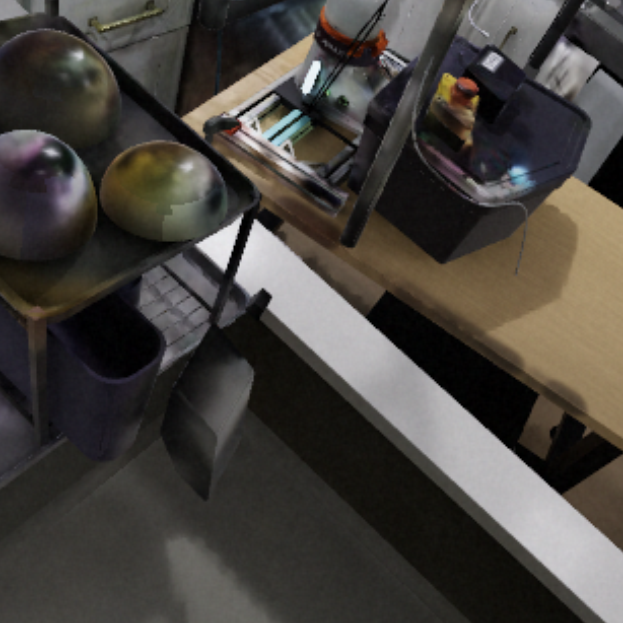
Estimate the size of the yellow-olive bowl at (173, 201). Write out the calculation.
True size ≈ 10.0 cm
Edges: (99, 190), (227, 190)
Size in pixels = 227 - 99 = 128 px
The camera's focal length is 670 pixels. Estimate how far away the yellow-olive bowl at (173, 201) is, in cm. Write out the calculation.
Distance from the camera = focal length · true size / size in pixels = 670 · 10.0 / 128 = 52.3 cm
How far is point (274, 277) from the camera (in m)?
0.874
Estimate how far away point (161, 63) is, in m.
1.486
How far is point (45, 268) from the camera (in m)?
0.501
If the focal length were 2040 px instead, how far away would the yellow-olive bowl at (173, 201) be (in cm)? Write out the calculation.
Distance from the camera = focal length · true size / size in pixels = 2040 · 10.0 / 128 = 159.4 cm
